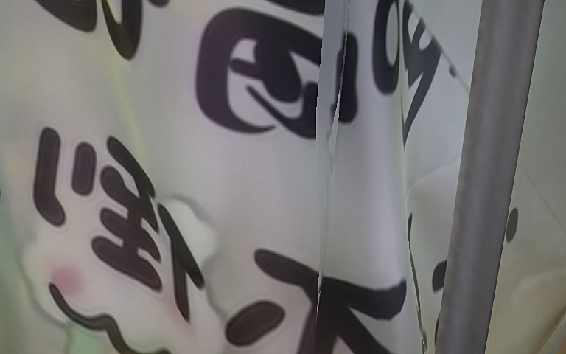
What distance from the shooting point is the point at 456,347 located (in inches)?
14.08

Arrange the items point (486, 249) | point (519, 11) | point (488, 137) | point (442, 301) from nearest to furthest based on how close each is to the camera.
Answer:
point (519, 11) → point (488, 137) → point (486, 249) → point (442, 301)

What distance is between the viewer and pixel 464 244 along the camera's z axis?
336mm

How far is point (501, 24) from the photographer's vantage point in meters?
0.294

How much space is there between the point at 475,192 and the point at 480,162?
0.037 ft

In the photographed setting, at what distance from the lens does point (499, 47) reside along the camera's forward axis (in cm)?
29.8

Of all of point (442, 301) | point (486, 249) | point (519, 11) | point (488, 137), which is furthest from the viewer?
point (442, 301)

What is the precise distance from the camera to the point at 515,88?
304mm

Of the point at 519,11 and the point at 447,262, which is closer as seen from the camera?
the point at 519,11

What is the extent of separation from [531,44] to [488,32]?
13mm

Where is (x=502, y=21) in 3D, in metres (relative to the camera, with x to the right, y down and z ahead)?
(0.064, -0.046, 0.293)

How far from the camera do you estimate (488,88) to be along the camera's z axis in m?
0.305

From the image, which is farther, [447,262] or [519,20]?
[447,262]

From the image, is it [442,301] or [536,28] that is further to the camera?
[442,301]

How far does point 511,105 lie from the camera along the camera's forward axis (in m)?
0.307

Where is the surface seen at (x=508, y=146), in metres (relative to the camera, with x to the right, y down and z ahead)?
(0.071, -0.010, 0.315)

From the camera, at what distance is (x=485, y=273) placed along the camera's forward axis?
0.340m

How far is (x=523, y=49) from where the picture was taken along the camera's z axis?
11.71 inches

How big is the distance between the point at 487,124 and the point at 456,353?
9.3cm

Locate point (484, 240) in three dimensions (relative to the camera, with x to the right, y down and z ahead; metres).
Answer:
(0.067, 0.021, 0.333)

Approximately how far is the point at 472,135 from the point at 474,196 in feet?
0.070
